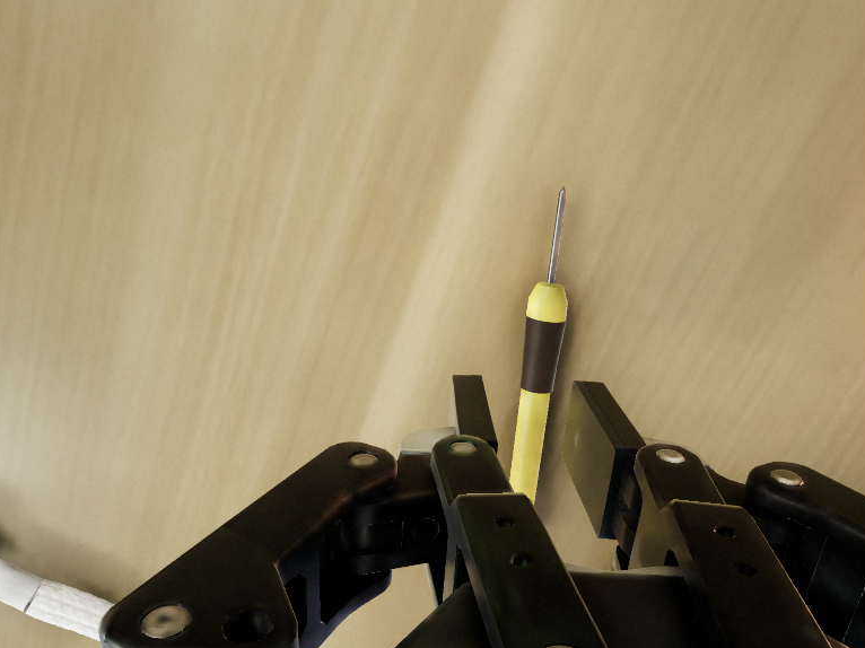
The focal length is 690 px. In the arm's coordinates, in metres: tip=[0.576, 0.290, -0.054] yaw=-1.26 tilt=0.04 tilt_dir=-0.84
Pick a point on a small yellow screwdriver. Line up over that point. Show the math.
Small yellow screwdriver: at (535, 346)
Spot straight below the gripper: (500, 366)
Error right in the picture ≈ 0.007 m
Error up in the picture ≈ 0.010 m
Picture right, in the arm's axes = (cos(yaw), sin(yaw)) = (cos(-1.26), sin(-1.26)) = (0.306, -0.952)
Picture up, in the arm's axes = (-sin(yaw), cos(yaw)) = (0.952, 0.306)
Move = error right × picture right + error up × picture up = 0.007 × (0.306, -0.952) + 0.010 × (0.952, 0.306) = (0.012, -0.004) m
Target = tip + move = (0.576, 0.290) + (0.012, -0.004) = (0.588, 0.286) m
Distance to move = √(0.012² + (-0.004)²) = 0.013 m
Lined up to begin with (within 0.02 m)? 0.013 < 0.02, so yes
